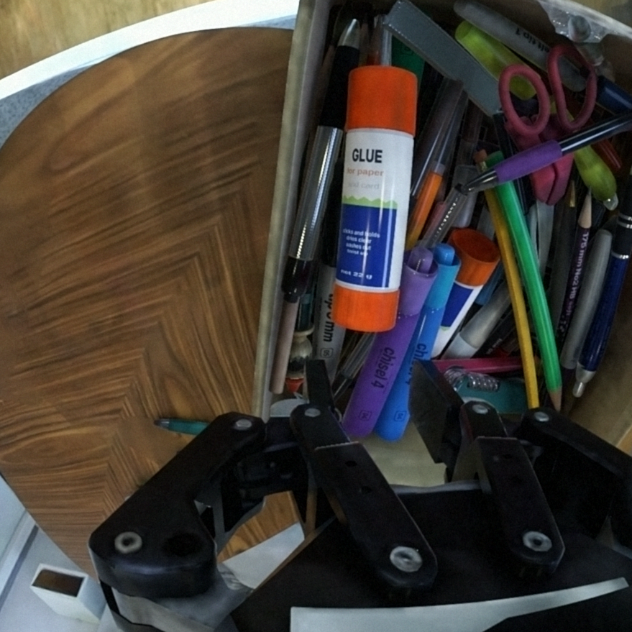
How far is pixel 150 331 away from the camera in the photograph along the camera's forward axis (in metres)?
0.310

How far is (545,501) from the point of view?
0.253 ft

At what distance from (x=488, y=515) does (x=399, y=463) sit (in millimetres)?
163

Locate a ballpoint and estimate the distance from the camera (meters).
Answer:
(612,284), 0.200 meters

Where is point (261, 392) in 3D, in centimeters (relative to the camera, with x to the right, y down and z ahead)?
(-2.4, 3.4, 19.6)

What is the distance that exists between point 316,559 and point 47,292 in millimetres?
308

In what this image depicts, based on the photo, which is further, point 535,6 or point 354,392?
point 354,392

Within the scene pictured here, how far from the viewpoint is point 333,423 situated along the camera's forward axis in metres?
0.112

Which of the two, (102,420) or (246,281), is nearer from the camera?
(246,281)

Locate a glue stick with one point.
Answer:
(383, 248)

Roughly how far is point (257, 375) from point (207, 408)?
0.172 metres

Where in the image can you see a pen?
[583,137]

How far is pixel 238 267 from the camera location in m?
0.283

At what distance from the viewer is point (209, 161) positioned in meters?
0.249

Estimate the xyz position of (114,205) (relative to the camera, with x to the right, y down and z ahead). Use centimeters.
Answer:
(-12.7, -7.3, 26.3)

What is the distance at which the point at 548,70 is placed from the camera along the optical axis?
0.163 meters

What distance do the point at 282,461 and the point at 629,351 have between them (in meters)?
0.205

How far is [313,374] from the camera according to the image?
14.9cm

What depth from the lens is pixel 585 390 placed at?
0.791 feet

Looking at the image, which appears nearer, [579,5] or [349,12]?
[579,5]
